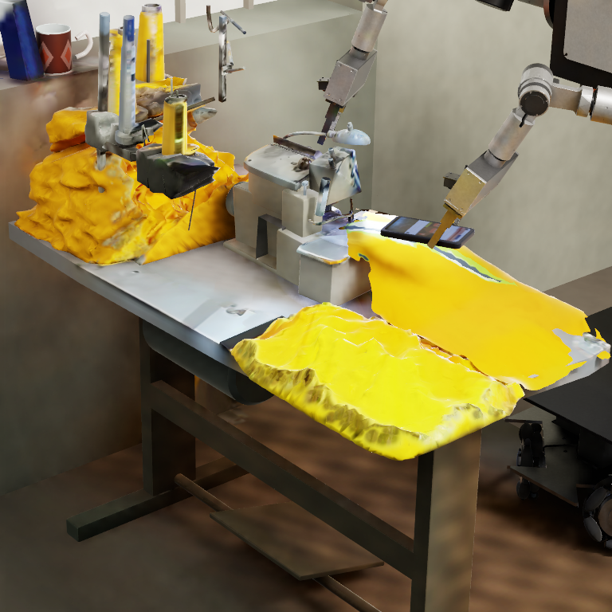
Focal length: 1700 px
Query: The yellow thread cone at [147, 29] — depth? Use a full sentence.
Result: From the lens, the yellow thread cone at [147, 29] is about 11.0 feet away.
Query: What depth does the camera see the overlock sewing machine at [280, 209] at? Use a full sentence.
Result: The overlock sewing machine at [280, 209] appears at a camera distance of 10.4 feet.
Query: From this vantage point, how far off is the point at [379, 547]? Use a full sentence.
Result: The point at [379, 547] lies at roughly 10.3 feet from the camera.
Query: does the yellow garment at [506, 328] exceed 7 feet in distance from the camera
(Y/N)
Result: Y
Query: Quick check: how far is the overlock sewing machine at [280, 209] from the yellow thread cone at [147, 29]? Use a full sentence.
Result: The direct distance between the overlock sewing machine at [280, 209] and the yellow thread cone at [147, 29] works out to 1.6 feet.
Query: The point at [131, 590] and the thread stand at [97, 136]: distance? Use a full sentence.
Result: Going straight from the point at [131, 590] to the thread stand at [97, 136] covers 3.1 feet.
